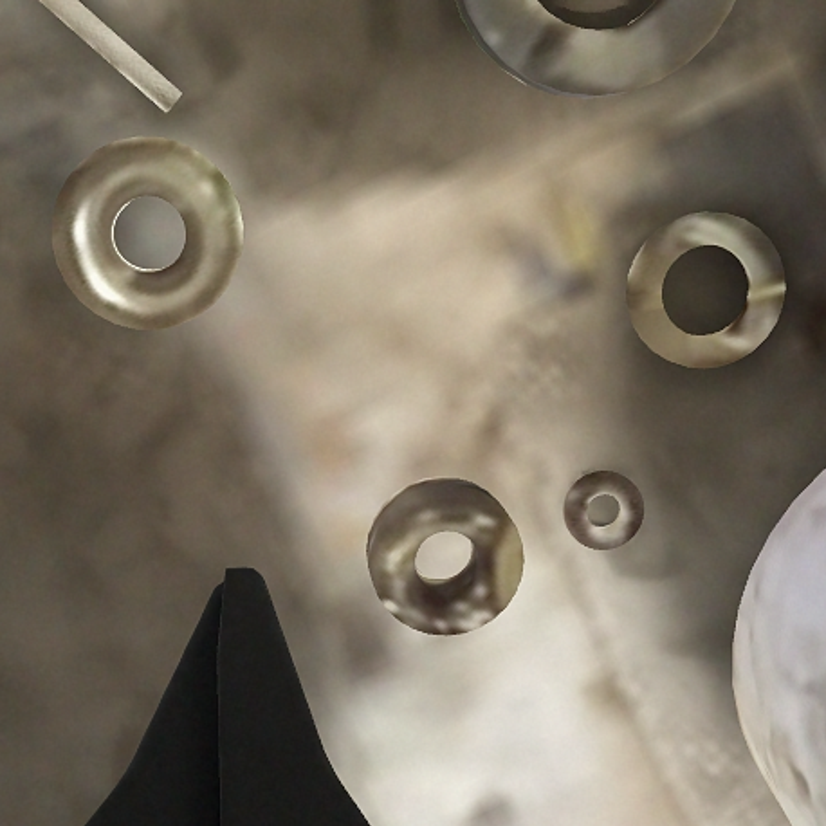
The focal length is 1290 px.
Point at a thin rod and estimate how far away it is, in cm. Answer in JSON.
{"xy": [73, 18], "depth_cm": 26.6}
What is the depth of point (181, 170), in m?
0.267
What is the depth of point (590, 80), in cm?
26.5
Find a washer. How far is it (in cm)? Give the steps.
Pixel: (761, 276)
Edges: (649, 346), (762, 232)
Apparent size = √((762 - 649)² + (346 - 232)²) = 161 px
True size ≈ 3.4 cm
Depth = focal length · true size / apparent size = 1290 · 3.4 / 161 = 27.2 cm
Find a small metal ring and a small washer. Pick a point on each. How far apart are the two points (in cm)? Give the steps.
Small metal ring: pixel (132, 287), depth ≈ 27.1 cm
Small washer: pixel (601, 482), depth ≈ 28.8 cm
Difference in the image plane ≈ 11.1 cm
Depth difference = 28.8 - 27.1 = 1.7 cm
Distance = √(difference in the image plane² + depth difference²) = √(11.1² + 1.7²) = 11.2 cm
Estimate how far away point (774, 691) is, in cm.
26.5
